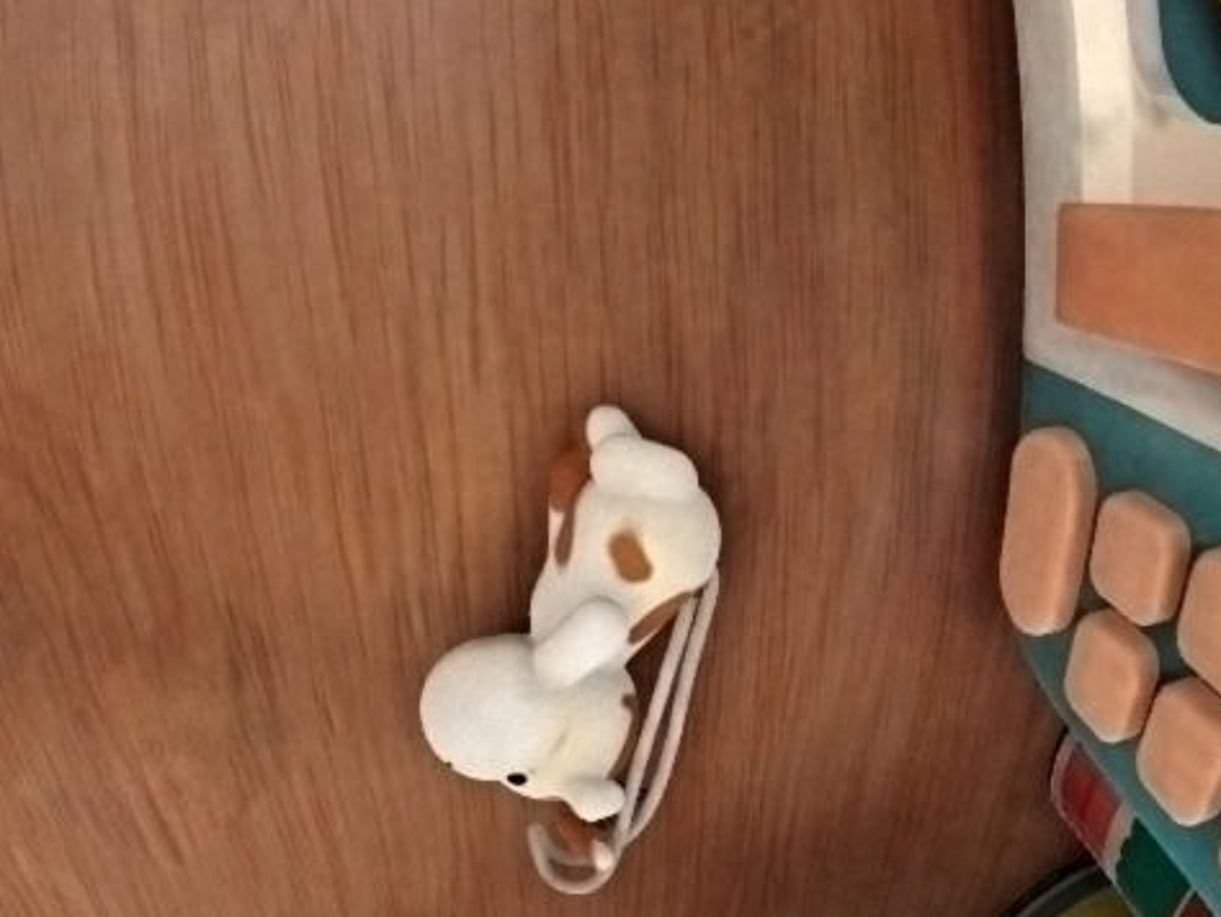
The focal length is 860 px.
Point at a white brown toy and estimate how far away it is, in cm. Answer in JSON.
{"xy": [501, 717], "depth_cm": 12.8}
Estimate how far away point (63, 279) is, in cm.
13.0
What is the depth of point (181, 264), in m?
0.130
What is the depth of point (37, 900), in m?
0.182
